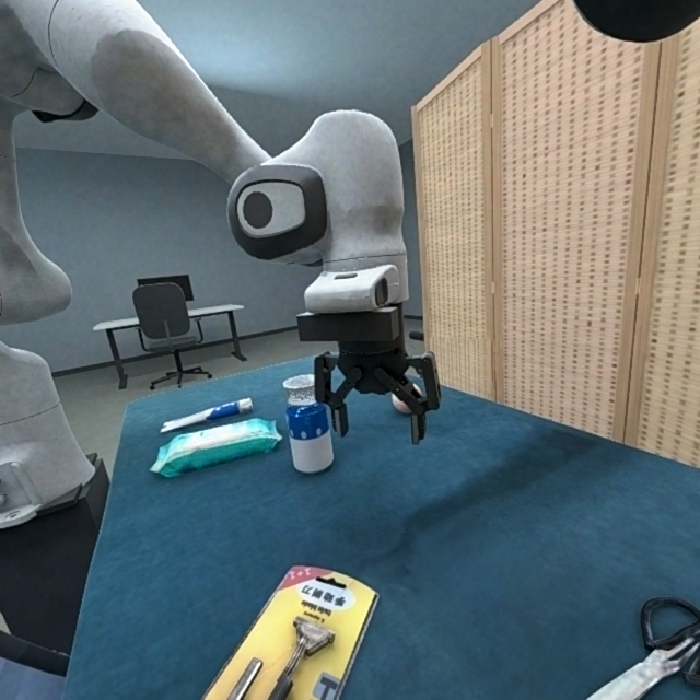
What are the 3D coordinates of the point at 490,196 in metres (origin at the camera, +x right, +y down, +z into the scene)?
(0.537, -0.588, 1.253)

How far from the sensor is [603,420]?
42.59 inches

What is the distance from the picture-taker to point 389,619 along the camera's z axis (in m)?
0.29

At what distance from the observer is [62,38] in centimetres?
30.6

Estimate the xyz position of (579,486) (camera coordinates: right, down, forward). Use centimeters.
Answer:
(30.1, 17.9, 43.0)

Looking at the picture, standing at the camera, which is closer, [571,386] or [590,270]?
[590,270]

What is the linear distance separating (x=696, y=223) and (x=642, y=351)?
34.7 centimetres

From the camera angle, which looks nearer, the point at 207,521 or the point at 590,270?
the point at 207,521

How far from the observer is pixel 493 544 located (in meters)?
0.36

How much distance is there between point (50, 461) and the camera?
1.703ft

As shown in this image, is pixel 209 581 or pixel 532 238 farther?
pixel 532 238

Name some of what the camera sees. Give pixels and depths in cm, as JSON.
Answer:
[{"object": "green wet wipes pack", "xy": [249, 440], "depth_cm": 59.0}, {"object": "yellow razor package", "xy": [310, 662], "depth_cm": 26.5}, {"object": "black handled scissors", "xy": [653, 673], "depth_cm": 23.3}]

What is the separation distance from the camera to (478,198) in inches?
51.41

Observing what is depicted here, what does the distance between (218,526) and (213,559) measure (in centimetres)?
5.4

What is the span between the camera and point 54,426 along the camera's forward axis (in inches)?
20.88

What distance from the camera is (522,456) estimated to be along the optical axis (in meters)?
0.51

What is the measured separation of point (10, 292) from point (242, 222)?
0.43 meters

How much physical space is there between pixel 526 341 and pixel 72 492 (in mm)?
1376
